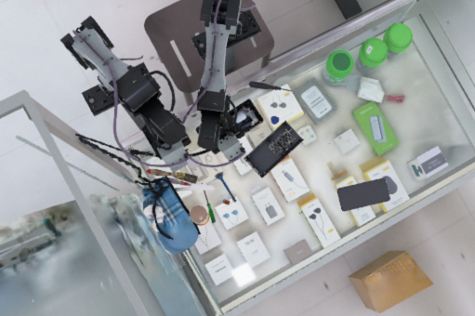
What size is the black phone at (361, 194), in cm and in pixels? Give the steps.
Real size ≈ 16.3 cm
Opposite edges: (339, 200), (388, 188)
Size in the image = √((388 − 339)² + (200 − 188)²) = 50 px
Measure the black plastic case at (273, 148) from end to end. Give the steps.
Real size ≈ 18.0 cm
Opposite edges: (252, 168), (294, 130)
Size in the image = √((294 − 252)² + (168 − 130)²) = 57 px
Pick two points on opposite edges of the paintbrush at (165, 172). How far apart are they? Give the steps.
Real size ≈ 15.1 cm
Opposite edges: (147, 169), (196, 179)
Size in the image = √((196 − 147)² + (179 − 169)²) = 50 px
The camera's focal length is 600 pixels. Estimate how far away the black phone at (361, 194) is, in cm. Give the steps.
Distance = focal length × real size / size in the image = 600 × 16.3 / 50 = 195.6 cm
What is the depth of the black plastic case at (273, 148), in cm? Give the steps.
Distance = focal length × real size / size in the image = 600 × 18.0 / 57 = 189.5 cm
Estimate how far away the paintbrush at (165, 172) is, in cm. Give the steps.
Distance = focal length × real size / size in the image = 600 × 15.1 / 50 = 181.2 cm
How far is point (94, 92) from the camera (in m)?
1.818
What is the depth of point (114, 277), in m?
1.845
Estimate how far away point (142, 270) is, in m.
1.836
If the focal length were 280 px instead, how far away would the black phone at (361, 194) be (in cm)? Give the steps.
Distance = focal length × real size / size in the image = 280 × 16.3 / 50 = 91.3 cm
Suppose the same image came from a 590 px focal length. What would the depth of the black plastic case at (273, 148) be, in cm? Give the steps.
Distance = focal length × real size / size in the image = 590 × 18.0 / 57 = 186.3 cm
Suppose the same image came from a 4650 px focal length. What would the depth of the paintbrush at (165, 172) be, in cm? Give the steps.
Distance = focal length × real size / size in the image = 4650 × 15.1 / 50 = 1404.3 cm
